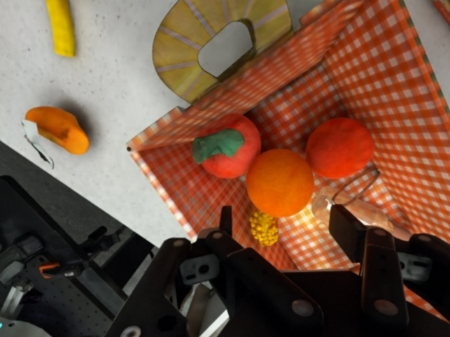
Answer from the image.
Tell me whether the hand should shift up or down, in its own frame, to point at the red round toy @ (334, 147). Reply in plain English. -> It's up in the gripper's frame.
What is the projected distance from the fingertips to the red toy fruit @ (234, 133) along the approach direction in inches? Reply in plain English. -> Approximately 1.4 inches.
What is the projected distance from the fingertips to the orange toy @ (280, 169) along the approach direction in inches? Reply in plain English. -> Approximately 0.9 inches.
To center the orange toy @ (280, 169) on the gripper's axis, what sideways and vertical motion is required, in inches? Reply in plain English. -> Shift 0.2 inches right and 1.0 inches up.
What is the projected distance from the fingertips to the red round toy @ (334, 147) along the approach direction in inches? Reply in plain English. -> Approximately 1.3 inches.
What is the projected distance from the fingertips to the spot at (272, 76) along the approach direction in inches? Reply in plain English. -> Approximately 1.3 inches.
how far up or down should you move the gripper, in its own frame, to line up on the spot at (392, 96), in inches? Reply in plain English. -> The gripper should go 3.1 inches up.
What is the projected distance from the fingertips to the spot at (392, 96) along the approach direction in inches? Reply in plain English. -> Approximately 0.5 inches.
